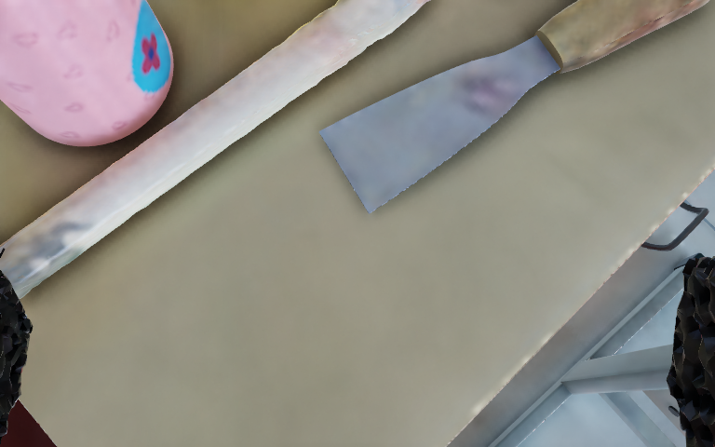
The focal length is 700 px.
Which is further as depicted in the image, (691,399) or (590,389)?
(590,389)

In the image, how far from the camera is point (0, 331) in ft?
0.31

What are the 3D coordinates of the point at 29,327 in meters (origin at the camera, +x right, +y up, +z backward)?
(-0.047, -0.015, -0.100)

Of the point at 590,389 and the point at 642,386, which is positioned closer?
the point at 642,386

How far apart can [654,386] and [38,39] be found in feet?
1.98

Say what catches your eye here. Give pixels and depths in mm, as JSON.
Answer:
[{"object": "beige desk", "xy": [613, 372], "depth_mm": 719}, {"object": "metal scraper", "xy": [484, 94], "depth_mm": 281}]

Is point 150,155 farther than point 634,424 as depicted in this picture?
No

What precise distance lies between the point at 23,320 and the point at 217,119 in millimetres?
176

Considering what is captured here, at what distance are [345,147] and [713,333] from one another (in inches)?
8.00

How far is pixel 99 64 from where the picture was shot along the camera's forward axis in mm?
236

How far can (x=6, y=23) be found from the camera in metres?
0.20

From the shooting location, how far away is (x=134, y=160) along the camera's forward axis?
10.37 inches

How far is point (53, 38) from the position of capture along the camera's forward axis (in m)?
0.21

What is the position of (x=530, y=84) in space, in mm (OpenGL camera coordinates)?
(69, 56, -281)

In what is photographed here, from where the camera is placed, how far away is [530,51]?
0.930 feet

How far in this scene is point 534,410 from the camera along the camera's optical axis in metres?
0.88

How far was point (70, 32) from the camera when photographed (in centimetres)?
21.6
